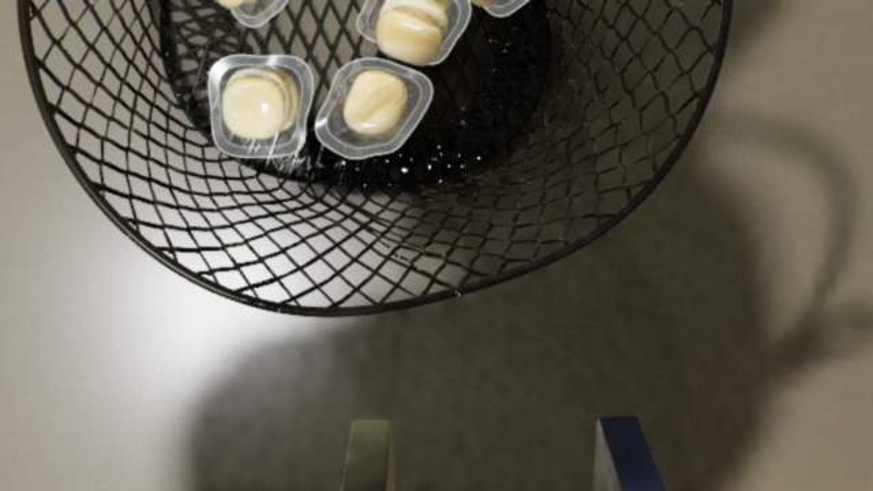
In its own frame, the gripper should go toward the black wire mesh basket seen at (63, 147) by 11.0cm to the left and 4.0cm up.
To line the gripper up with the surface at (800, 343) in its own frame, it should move 15.5cm to the right and 8.0cm down.
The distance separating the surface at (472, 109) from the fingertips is 21.4cm.
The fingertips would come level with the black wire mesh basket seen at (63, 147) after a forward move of 8.5cm.
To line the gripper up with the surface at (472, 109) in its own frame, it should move 0.4cm to the right and 2.6cm up.
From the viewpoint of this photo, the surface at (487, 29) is 34.4cm away.
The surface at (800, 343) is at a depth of 38.6cm.
